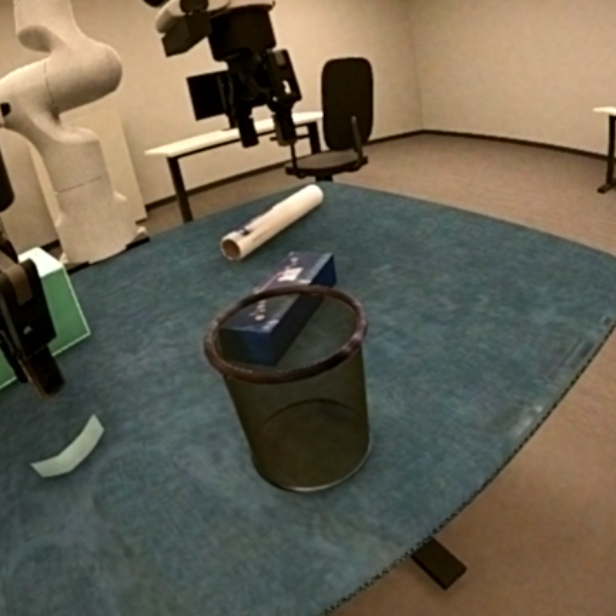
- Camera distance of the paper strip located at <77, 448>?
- 0.265 meters.
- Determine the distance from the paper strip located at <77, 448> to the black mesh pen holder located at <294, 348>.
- 0.186 meters.
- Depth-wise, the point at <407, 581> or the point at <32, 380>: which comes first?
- The point at <32, 380>.
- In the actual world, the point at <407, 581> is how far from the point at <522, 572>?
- 0.281 meters.
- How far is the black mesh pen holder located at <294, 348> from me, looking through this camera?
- 0.277 meters.
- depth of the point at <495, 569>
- 0.750 meters.
